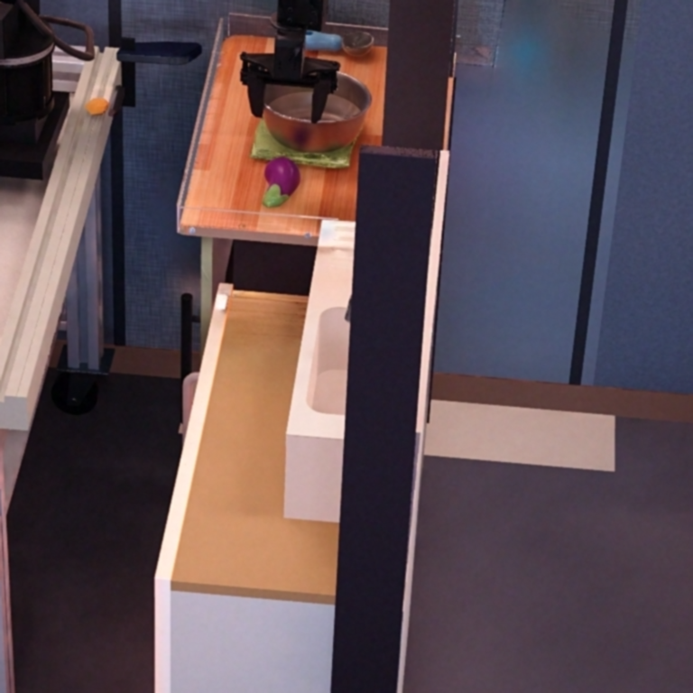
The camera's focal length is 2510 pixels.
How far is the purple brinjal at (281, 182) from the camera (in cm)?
266.7
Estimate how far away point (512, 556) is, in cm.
295.7
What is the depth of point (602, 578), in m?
2.932
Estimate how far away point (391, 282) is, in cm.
201.3
